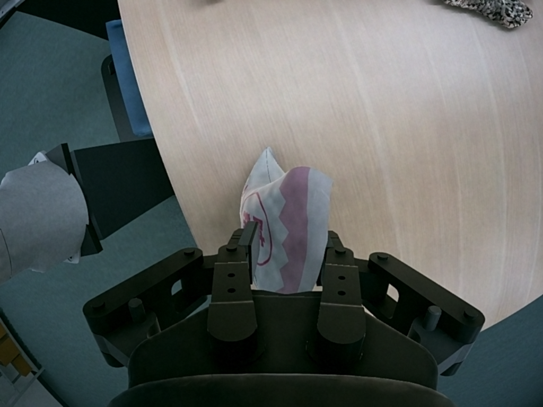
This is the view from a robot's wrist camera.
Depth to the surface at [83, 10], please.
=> approx. 38.0 centimetres
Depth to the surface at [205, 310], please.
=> approx. 7.5 centimetres
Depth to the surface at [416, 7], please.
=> approx. 21.6 centimetres
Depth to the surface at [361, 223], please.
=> approx. 29.6 centimetres
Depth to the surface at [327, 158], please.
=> approx. 27.8 centimetres
